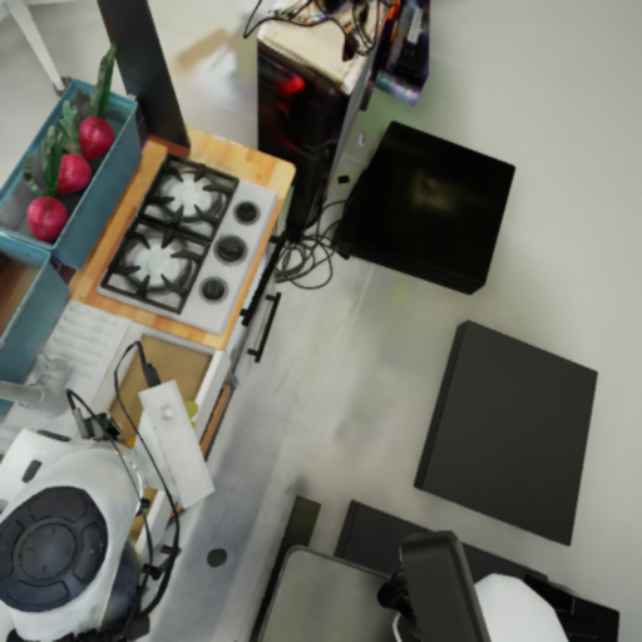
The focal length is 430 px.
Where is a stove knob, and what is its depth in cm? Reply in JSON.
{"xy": [228, 252], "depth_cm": 74.8}
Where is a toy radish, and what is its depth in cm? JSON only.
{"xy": [52, 220], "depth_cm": 59.2}
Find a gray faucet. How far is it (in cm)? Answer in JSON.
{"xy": [5, 390], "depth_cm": 52.3}
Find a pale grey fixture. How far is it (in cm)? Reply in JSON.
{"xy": [53, 369], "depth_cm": 63.0}
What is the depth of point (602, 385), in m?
1.440
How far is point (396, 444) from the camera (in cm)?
129.7
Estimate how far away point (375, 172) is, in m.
1.433
